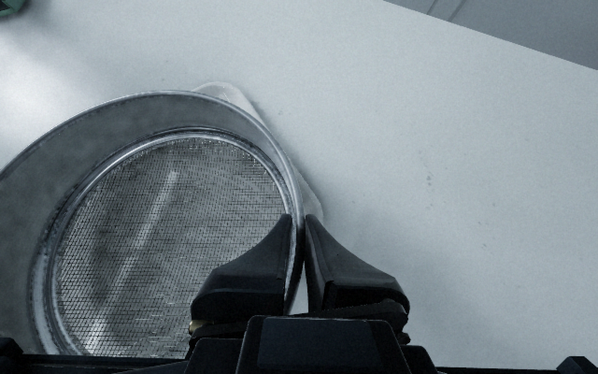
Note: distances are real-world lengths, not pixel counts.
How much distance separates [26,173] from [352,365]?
228 mm

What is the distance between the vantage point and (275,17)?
239mm

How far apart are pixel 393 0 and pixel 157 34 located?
0.69 meters

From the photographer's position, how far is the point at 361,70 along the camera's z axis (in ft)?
0.73

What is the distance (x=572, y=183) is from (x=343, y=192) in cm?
23.4

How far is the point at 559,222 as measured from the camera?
7.24 inches

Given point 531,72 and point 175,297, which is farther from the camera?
point 531,72

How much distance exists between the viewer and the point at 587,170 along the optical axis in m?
0.20

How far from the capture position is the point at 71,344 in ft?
0.43

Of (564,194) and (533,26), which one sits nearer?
(564,194)

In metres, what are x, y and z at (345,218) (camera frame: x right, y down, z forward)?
(0.044, 0.029, 0.180)

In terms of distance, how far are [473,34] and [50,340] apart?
1.637 feet

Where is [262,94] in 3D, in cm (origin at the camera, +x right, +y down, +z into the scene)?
(-4.1, -10.2, 21.1)

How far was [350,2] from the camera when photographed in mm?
249

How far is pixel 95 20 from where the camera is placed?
23.1 centimetres

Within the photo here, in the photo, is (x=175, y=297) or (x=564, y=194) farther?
(x=564, y=194)

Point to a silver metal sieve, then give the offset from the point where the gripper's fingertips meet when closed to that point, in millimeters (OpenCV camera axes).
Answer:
(56, 164), offset (-184, -43, 22)

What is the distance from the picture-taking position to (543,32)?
52.5 centimetres
